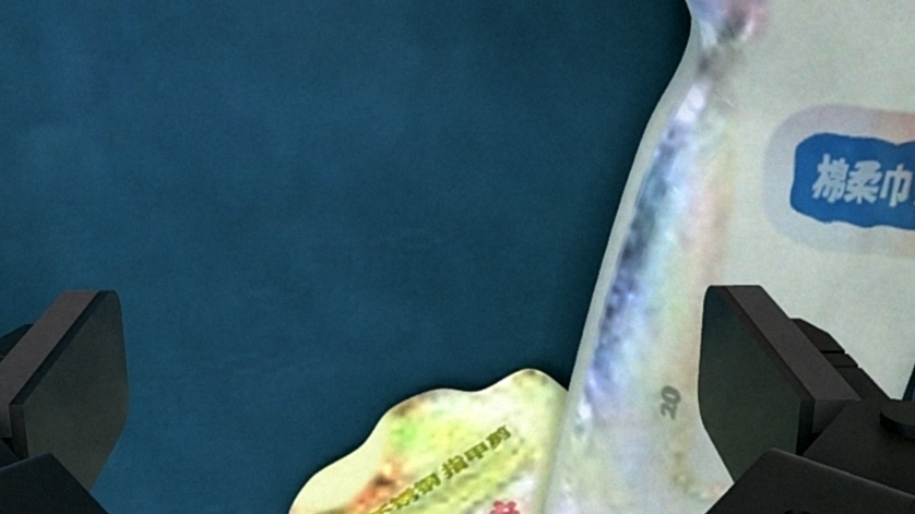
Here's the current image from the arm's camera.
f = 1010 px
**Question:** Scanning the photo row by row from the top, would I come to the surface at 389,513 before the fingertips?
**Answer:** No.

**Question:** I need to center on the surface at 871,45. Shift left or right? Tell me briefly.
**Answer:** I'm going with right.

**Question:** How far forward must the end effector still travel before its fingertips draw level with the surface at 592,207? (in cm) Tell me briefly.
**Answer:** 11.6 cm from the fingertips.

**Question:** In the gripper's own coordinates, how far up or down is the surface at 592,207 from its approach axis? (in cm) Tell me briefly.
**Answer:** It's 1.6 cm down.

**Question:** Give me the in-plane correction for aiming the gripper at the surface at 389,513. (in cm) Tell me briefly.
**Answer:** Translate 0.6 cm left and 9.9 cm down.

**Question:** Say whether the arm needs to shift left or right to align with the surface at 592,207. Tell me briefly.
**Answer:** Right.

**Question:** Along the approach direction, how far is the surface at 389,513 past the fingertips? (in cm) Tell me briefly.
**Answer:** Around 9.9 cm to go.

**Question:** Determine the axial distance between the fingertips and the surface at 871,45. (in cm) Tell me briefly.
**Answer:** About 9.2 cm, forward only.

